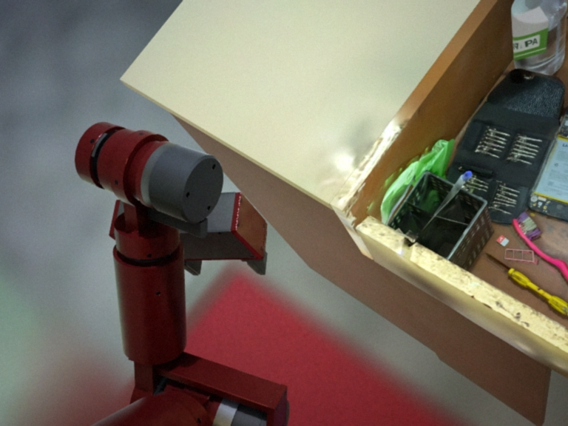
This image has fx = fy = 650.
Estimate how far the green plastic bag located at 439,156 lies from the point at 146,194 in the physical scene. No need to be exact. about 46 cm
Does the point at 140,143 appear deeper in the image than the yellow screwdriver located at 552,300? no
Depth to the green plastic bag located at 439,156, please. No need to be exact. about 84 cm
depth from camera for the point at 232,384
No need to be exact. about 62 cm
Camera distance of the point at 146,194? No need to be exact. about 51 cm
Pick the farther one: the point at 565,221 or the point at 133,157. the point at 565,221
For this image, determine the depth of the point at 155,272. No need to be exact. about 56 cm
